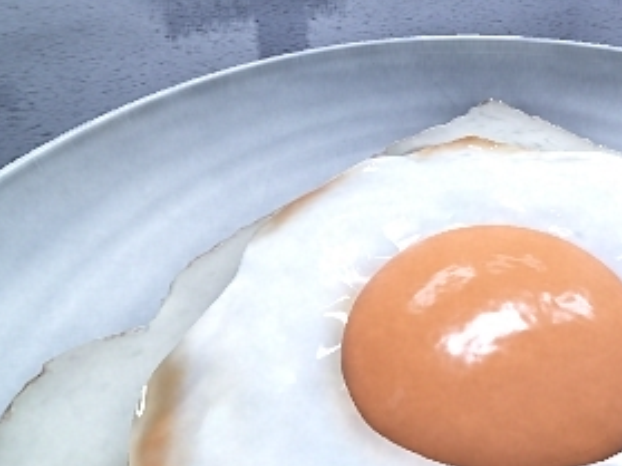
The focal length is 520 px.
please estimate depth for point (210, 391)
Answer: 0.069m
Guess how far point (230, 244) is from the lens.
Answer: 0.098m
Taking depth into account, what's the distance between point (39, 72) and point (529, 195)?
Answer: 0.201m
camera to point (529, 195) distance pls
Answer: 0.084m
Point (201, 393) vs point (39, 72), which is nearer the lens?
Answer: point (201, 393)
